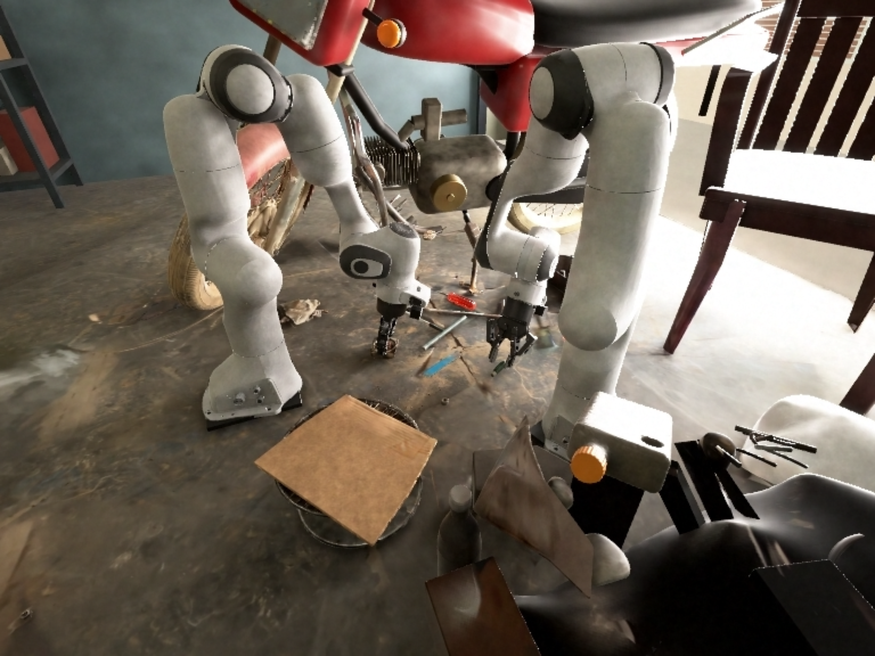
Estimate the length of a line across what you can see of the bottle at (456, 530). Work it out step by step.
Actual size ≈ 5.4 cm
Edges: (438, 530), (479, 530)
Size in the image = 479 − 438 = 41 px
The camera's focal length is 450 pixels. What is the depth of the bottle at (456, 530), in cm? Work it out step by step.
Depth = focal length × actual size / size in the image = 450 × 5.4 / 41 = 59.3 cm
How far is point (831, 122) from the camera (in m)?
1.131
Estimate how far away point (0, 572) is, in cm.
74.0
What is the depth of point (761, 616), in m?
0.517
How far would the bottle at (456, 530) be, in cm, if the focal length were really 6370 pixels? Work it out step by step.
Depth = focal length × actual size / size in the image = 6370 × 5.4 / 41 = 839.0 cm
